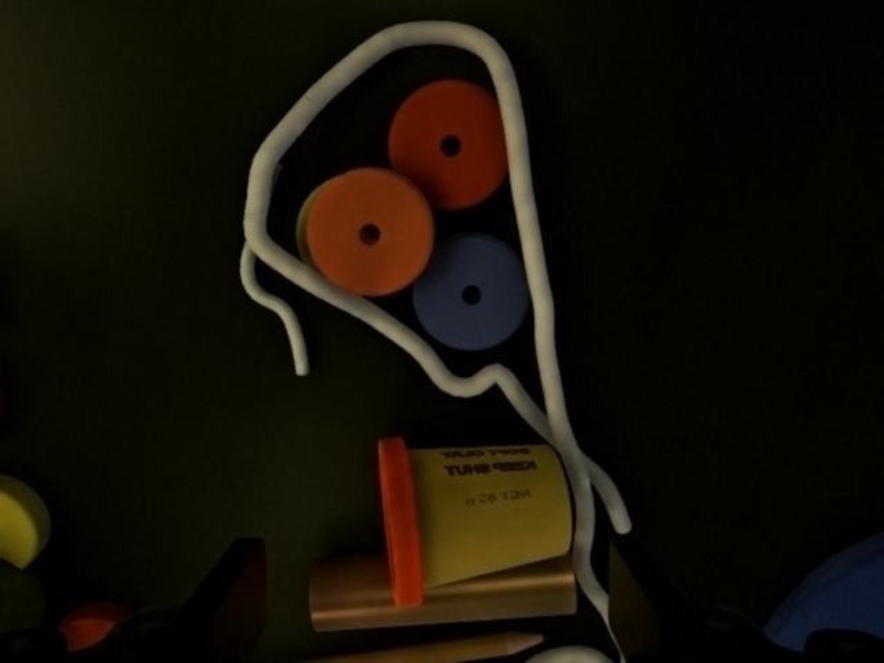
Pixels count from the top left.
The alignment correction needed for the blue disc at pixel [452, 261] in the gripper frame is 0.004 m to the right and 0.075 m up.
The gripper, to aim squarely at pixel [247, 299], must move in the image up.
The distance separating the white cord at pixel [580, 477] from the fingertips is 0.068 m.
